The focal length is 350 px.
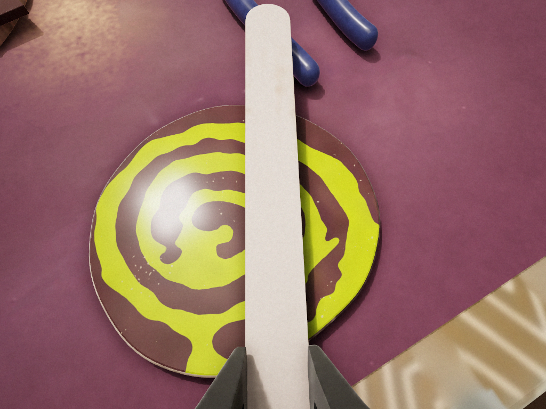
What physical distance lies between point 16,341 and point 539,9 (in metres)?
0.297

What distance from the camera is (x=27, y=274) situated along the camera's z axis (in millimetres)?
138

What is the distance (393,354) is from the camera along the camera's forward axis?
5.04 inches

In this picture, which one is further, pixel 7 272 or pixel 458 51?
pixel 458 51

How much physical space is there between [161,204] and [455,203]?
12.3cm

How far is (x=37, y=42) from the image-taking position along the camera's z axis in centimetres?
18.5

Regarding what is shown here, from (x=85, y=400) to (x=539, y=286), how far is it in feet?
0.572

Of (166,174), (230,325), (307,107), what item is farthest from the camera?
(307,107)

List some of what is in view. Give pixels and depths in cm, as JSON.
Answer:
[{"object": "blue handled pliers", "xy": [359, 36], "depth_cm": 17.4}, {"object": "white nail file", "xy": [279, 212], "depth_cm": 12.3}]

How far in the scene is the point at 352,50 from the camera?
184mm

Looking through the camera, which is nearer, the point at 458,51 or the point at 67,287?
the point at 67,287

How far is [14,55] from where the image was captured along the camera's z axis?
0.595 feet

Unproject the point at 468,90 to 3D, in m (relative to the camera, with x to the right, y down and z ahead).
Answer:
(0.097, -0.056, 0.174)

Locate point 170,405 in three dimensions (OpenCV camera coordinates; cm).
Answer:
(-3.5, 6.9, 12.2)

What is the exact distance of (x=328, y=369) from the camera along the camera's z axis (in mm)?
87

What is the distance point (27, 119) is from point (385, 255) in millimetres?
174

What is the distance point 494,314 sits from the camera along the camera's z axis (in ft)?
0.443

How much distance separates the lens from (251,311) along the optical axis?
0.366 ft
